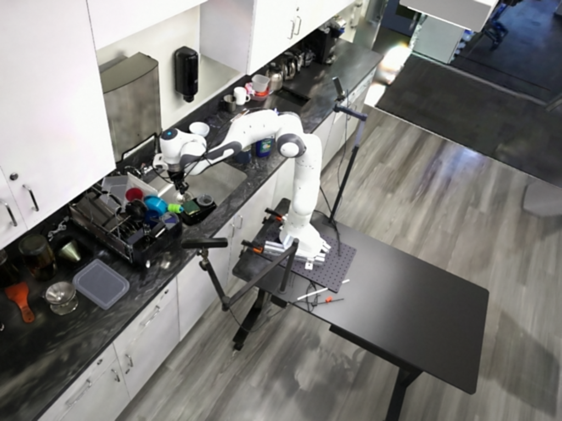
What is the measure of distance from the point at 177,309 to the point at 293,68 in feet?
6.341

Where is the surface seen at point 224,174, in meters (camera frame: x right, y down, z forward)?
(-0.339, -0.214, 2.537)

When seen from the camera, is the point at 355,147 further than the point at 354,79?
No

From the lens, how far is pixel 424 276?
2.205m

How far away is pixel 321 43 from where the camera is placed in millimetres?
3321

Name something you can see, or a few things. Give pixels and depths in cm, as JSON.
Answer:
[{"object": "plastic lid", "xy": [95, 284], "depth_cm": 182.0}, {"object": "brown translucent canister", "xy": [37, 274], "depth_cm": 174.2}, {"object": "wall cupboard door", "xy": [267, 32], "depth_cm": 223.6}, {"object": "black dish rack", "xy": [88, 225], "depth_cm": 189.7}]

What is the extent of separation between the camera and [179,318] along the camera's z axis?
2.274 metres

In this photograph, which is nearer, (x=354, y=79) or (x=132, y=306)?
(x=132, y=306)

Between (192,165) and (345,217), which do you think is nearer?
(192,165)

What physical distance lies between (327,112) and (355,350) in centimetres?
161.3

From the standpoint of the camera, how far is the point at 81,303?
1.752 metres

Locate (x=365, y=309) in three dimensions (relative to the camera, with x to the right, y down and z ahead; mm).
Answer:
(401, 469, 2014)

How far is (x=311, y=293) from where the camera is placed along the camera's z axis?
2.016 meters

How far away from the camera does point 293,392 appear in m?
2.507

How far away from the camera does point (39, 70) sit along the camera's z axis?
117.9cm

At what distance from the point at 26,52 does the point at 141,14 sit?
0.428 meters

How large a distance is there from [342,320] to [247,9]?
154.8cm

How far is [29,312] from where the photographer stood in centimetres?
169.0
